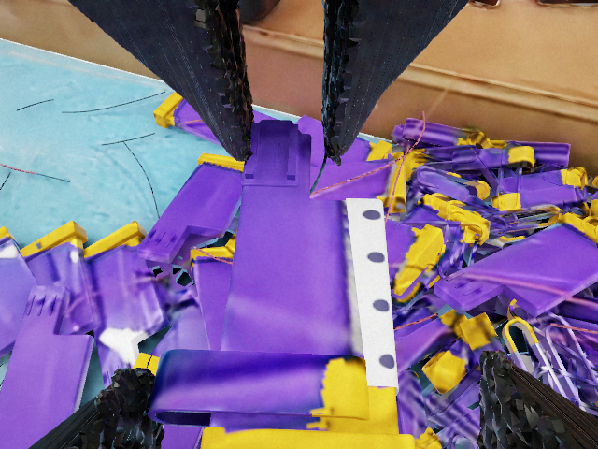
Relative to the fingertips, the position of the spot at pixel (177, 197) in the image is higher.
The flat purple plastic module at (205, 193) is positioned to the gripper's left.
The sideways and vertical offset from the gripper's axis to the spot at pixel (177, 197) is 7 cm left and 4 cm down.
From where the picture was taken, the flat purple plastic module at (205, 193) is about 26 cm away.
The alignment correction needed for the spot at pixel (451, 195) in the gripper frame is 7 cm right and 3 cm down.
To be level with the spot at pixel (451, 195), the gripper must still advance 16 cm.
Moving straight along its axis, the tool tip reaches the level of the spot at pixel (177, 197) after 16 cm.
